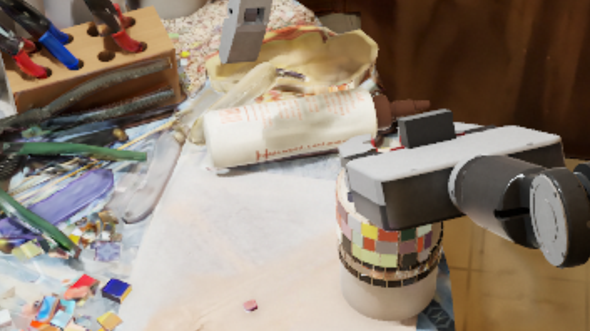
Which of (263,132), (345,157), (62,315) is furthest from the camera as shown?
(263,132)

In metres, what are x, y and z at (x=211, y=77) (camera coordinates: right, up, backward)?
(-0.098, 0.103, -1.452)

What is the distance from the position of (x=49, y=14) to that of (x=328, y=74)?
1.110 feet

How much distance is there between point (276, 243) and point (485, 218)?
51.7 centimetres

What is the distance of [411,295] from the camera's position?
1193 mm

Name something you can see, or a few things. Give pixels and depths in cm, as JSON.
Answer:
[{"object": "white glue bottle", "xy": [281, 127], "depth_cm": 133.7}]

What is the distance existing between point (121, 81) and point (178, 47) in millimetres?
169

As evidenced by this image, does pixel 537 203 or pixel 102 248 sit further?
pixel 102 248

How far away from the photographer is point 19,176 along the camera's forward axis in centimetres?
135.2

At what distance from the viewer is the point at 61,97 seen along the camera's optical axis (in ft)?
4.459

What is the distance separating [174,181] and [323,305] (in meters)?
0.238

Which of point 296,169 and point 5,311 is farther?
point 296,169

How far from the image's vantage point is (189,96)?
4.775 feet

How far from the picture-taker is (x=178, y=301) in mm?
1242

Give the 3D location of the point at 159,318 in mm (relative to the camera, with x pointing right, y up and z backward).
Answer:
(-134, -151, -1228)

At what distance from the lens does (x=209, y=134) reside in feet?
4.356

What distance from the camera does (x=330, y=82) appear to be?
1.431 m

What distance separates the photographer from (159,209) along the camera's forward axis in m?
1.330
